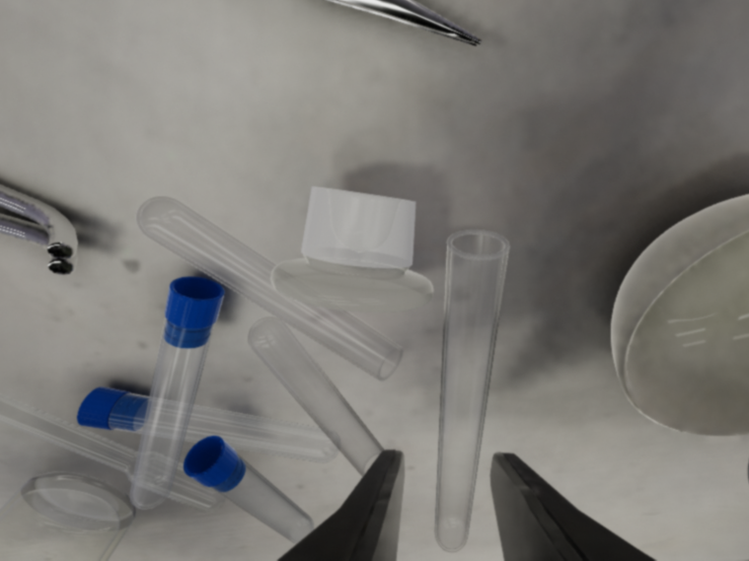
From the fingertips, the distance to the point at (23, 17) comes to 5in.
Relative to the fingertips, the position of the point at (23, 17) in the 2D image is higher.
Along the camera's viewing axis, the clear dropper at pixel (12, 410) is 5in out.
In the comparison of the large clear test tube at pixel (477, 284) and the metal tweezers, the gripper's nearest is the large clear test tube.
